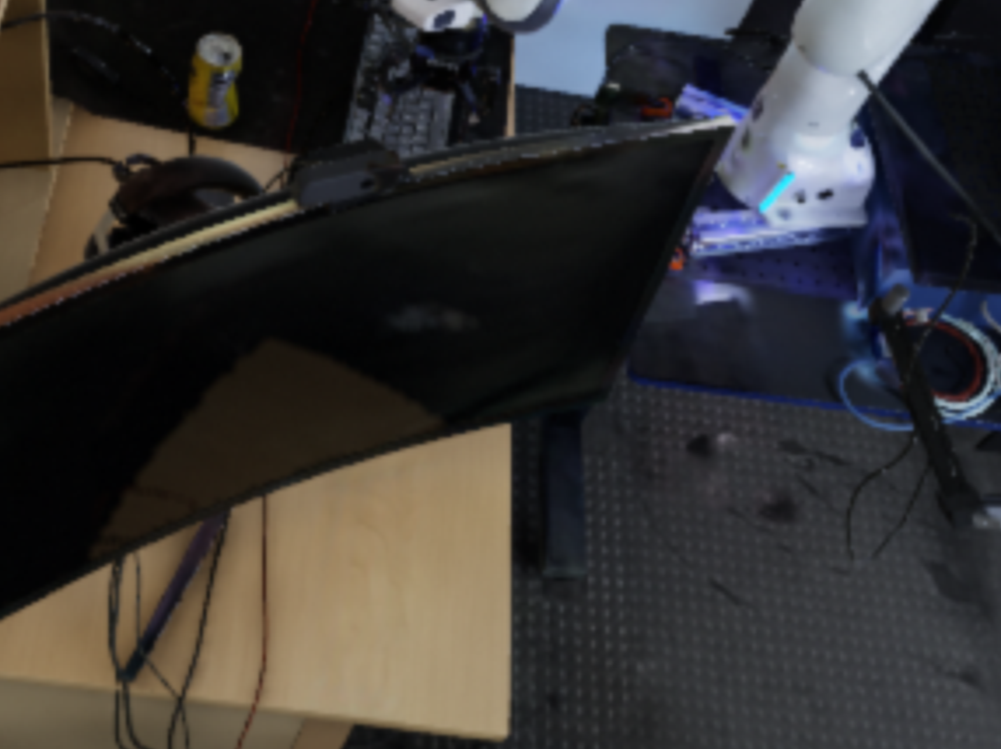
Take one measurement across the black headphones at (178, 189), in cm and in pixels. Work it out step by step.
Real span ~ 15.2 cm
Edge pixels: (98, 220), (241, 166)
Apparent span = sqrt((241 - 98)**2 + (220 - 166)**2) = 153 px
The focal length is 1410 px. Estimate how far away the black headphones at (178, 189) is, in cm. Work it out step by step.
Distance from the camera = focal length * real span / apparent span = 1410 * 15.2 / 153 = 140.1 cm
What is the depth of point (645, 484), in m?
2.475
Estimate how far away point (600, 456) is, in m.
2.494
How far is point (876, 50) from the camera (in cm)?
153.3
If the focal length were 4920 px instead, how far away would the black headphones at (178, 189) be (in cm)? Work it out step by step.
Distance from the camera = focal length * real span / apparent span = 4920 * 15.2 / 153 = 488.8 cm
